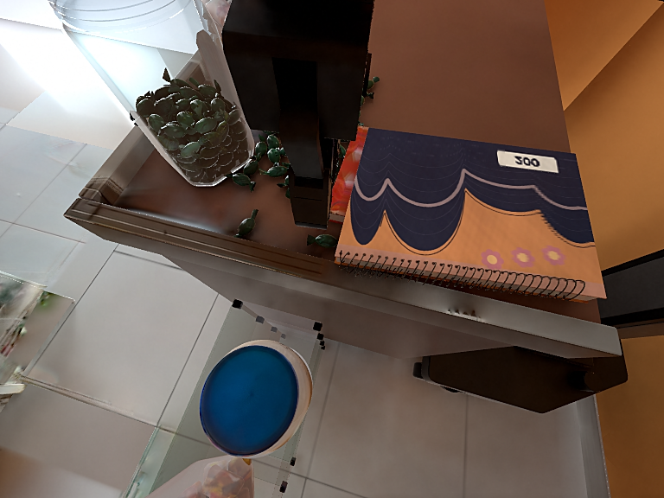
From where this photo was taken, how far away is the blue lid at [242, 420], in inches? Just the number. 11.8
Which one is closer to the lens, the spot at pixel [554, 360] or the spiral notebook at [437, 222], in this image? spiral notebook at [437, 222]
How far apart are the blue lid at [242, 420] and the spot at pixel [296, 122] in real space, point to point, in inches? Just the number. 13.1
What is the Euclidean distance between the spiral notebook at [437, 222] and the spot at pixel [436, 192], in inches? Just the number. 1.7
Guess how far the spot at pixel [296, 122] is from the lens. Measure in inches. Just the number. 4.5
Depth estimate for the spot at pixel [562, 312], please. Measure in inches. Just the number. 11.4
